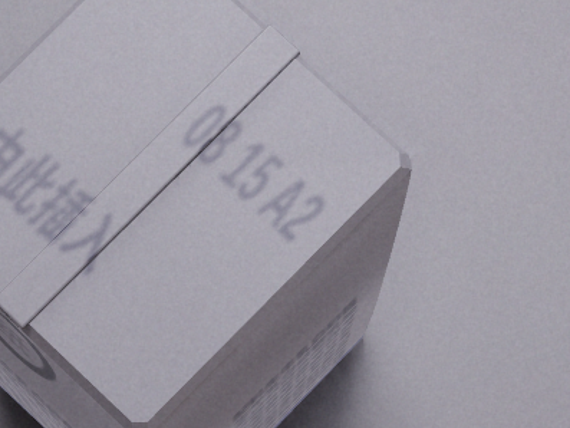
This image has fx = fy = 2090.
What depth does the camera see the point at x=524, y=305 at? approx. 339 mm
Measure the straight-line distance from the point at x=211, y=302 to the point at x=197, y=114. approx. 22 mm
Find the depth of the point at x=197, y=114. approx. 243 mm
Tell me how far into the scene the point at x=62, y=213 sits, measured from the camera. approx. 240 mm
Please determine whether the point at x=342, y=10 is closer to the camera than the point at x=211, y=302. no
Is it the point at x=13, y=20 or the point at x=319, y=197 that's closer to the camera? the point at x=319, y=197
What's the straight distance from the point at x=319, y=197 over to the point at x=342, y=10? approx. 115 mm
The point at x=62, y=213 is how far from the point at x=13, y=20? approx. 117 mm
